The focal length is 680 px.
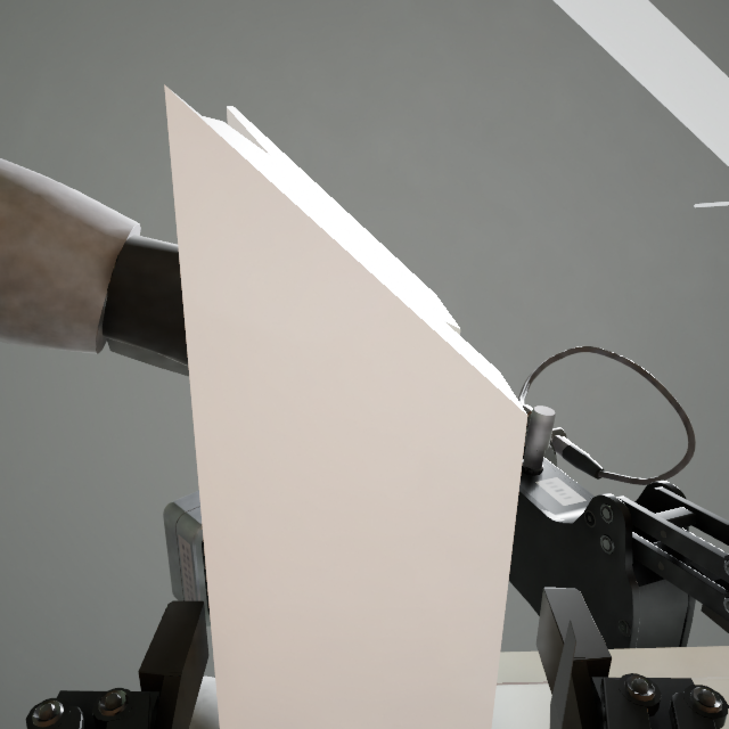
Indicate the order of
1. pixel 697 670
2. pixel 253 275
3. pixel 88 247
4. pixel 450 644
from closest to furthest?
pixel 253 275, pixel 450 644, pixel 697 670, pixel 88 247

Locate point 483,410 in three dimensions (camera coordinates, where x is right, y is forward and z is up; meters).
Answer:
(0.021, 0.120, -0.008)

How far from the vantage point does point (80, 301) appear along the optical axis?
1.079 feet

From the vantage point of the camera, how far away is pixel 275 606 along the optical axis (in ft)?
0.445

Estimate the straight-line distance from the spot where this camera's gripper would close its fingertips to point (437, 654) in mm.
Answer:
14

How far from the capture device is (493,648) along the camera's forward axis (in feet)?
0.461

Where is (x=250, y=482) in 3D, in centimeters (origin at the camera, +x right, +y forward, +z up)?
(-2.1, 12.5, -2.2)

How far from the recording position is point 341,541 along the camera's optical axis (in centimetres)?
13.0

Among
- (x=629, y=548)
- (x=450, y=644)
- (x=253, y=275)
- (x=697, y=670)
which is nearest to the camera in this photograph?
(x=253, y=275)

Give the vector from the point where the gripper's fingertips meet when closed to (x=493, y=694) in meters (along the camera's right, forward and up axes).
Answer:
(0.026, 0.002, -0.015)

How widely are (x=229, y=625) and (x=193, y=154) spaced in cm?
9.1

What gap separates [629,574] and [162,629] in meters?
0.140

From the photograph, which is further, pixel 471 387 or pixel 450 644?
pixel 450 644

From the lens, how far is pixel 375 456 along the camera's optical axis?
12.3cm

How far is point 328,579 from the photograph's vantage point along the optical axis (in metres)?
0.133

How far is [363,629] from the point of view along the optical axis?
0.453 ft

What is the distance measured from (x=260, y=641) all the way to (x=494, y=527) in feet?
0.175

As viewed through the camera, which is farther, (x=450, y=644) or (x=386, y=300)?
(x=450, y=644)

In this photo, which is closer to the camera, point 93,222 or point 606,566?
point 606,566

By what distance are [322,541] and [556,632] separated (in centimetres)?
4.8

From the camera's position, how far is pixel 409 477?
0.125 meters

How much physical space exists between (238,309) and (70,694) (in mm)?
74

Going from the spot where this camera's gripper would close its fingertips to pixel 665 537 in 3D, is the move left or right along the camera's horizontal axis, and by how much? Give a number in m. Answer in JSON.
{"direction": "right", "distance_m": 0.084}

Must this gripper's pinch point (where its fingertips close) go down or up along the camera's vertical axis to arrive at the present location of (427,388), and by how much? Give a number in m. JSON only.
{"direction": "up", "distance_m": 0.051}

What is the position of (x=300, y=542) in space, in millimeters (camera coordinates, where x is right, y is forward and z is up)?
(-12, 130, -34)

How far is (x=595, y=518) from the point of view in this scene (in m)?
0.216
